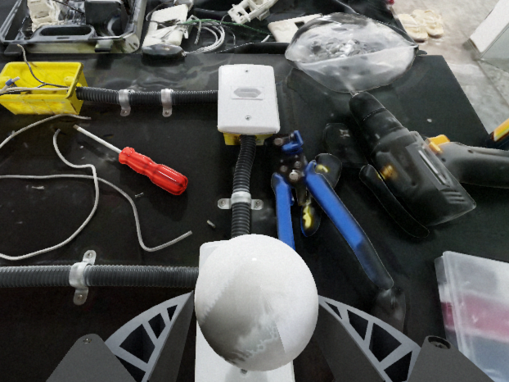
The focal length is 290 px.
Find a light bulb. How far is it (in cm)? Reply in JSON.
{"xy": [272, 314], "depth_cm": 11.4}
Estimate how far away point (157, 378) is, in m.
0.094
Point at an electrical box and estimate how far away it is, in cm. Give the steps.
Location: (250, 93)
Endpoints: (217, 104), (277, 104)
Size in the image = 277 - 217 = 60 px
Physical size: about 7.5 cm
Depth = focal length * physical size / size in the image = 290 * 7.5 / 60 = 36.2 cm
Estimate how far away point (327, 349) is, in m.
0.125
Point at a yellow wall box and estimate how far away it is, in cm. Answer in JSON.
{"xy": [29, 79], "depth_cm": 43.5}
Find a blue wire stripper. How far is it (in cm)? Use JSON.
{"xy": [279, 155], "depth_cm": 35.9}
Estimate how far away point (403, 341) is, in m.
0.105
